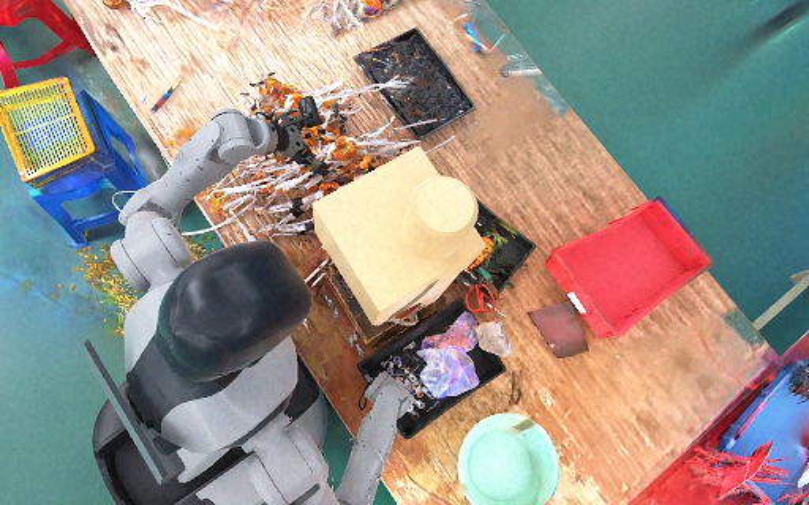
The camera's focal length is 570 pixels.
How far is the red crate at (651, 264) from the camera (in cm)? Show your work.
Real size ≈ 42.4 cm
Edge pixels: (573, 302), (682, 221)
Size in the image = √((682 − 573)² + (302 − 221)²) = 136 px
Depth = focal length × real size / size in the image = 570 × 42.4 / 136 = 177.7 cm
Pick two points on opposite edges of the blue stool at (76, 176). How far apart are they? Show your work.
Real size ≈ 42.8 cm
Edge pixels: (44, 209), (122, 131)
Size in the image = √((122 − 44)² + (209 − 131)²) = 110 px
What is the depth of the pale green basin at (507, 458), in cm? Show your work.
Real size ≈ 27.2 cm
Edge pixels: (458, 459), (557, 459)
Size in the image = 557 − 458 = 99 px
Depth = focal length × real size / size in the image = 570 × 27.2 / 99 = 156.6 cm
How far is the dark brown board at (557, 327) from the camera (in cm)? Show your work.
Real size ≈ 16.0 cm
Edge pixels: (548, 306), (569, 356)
Size in the image = √((569 − 548)² + (356 − 306)²) = 54 px
Depth = focal length × real size / size in the image = 570 × 16.0 / 54 = 168.9 cm
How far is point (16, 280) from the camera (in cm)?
227.0
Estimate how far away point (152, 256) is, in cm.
107.1
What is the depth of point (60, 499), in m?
2.086
